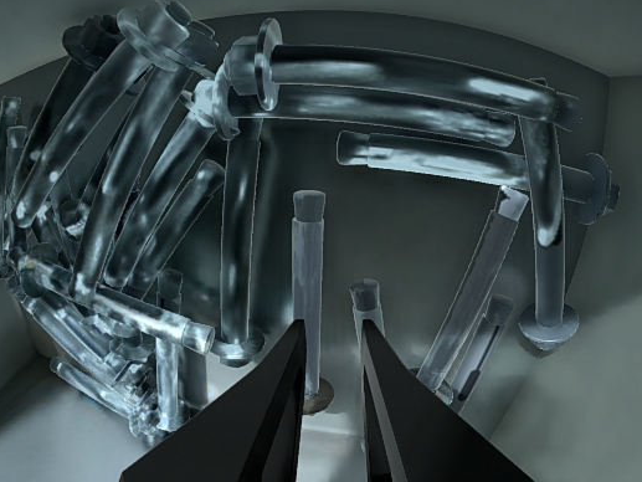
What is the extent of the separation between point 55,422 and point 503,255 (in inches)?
8.88

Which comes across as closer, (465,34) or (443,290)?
(465,34)

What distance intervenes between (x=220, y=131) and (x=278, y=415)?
0.068 metres

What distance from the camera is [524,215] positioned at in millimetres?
95

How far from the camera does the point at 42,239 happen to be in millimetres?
110

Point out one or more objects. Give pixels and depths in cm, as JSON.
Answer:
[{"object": "grey metal cylinder", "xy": [303, 288], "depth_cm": 10.4}, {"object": "metal bolt", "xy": [515, 203], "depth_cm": 8.6}]

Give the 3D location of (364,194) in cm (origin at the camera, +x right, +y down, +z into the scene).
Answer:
(1.3, -1.4, 10.2)

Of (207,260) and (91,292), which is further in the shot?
(207,260)

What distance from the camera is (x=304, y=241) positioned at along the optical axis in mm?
99

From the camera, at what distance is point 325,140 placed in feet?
0.321

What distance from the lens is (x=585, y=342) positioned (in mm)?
83

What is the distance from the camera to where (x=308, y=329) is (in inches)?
4.27

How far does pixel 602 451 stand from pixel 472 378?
2.24 inches

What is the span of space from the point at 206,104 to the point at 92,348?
0.112m

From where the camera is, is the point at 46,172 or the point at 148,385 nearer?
the point at 46,172

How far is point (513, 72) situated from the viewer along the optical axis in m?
0.081

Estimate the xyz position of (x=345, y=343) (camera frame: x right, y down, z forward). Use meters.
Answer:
(0.009, 0.039, 0.122)

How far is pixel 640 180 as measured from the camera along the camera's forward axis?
0.063 metres
